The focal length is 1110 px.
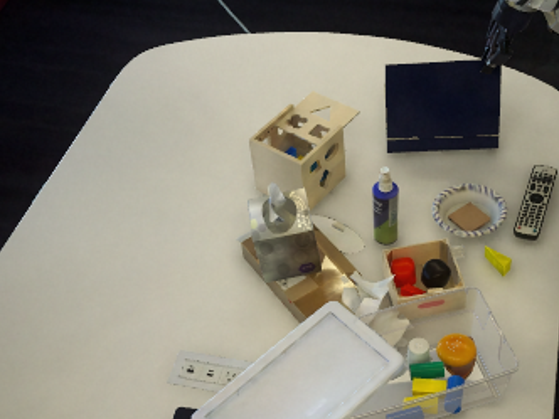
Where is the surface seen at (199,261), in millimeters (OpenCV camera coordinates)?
(-161, 105, 2242)

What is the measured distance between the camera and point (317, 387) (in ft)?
6.08

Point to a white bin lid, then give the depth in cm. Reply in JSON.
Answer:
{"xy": [335, 354], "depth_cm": 188.8}

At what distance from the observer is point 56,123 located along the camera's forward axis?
3779 millimetres

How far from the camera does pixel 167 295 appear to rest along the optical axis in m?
2.19

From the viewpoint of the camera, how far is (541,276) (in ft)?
6.98

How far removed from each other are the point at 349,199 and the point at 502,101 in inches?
17.99

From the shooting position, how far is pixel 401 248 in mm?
2133

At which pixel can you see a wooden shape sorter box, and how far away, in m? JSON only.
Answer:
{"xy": [268, 162], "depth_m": 2.279}

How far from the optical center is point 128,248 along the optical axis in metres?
2.29

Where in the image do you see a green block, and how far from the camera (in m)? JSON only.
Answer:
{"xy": [436, 372], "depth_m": 1.961}

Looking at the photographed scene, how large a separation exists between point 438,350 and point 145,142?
0.89m

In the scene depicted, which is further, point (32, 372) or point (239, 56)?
point (239, 56)

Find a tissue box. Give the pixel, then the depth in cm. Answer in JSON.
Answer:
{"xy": [295, 238], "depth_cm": 203.7}

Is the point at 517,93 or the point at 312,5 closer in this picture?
the point at 517,93

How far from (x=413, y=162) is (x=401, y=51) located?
0.39 meters

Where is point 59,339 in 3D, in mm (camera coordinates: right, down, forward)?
(-420, 248, 2134)

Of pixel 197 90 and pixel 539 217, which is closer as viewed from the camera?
pixel 539 217

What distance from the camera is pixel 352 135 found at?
2468mm

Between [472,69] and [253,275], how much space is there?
0.62m

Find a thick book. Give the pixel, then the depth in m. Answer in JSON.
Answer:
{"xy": [428, 95], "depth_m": 2.315}

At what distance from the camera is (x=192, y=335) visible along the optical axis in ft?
6.92
